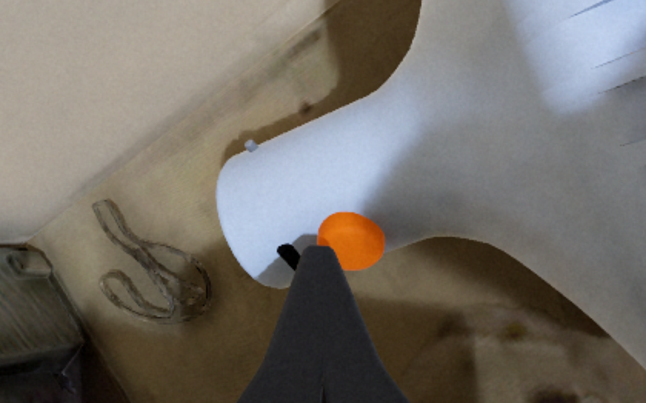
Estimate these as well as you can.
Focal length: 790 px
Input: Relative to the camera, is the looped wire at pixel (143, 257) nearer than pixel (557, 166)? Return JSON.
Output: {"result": false}
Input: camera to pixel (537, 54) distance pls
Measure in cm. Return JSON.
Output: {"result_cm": 8.0}
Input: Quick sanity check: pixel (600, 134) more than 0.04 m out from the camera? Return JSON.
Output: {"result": true}
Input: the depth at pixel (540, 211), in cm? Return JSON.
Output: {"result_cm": 10.0}
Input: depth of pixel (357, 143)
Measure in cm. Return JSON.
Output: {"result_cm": 13.7}
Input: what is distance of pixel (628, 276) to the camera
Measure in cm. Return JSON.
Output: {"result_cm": 8.3}
